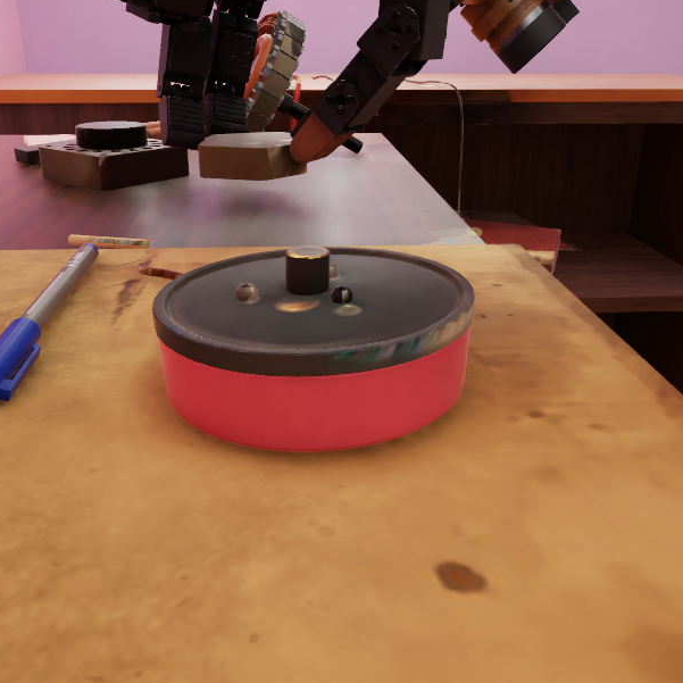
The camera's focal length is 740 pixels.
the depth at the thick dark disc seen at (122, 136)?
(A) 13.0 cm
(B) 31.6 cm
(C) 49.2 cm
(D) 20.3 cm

(C) 49.2 cm

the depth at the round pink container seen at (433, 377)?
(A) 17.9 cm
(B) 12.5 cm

(A) 17.9 cm

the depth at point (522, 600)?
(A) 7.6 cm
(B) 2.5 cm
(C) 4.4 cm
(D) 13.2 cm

(D) 13.2 cm

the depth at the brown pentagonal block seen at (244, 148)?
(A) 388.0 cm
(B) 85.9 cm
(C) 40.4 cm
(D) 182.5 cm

(C) 40.4 cm

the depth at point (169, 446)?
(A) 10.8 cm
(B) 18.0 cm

(B) 18.0 cm

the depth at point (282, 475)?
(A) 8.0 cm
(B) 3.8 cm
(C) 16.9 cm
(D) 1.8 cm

(C) 16.9 cm

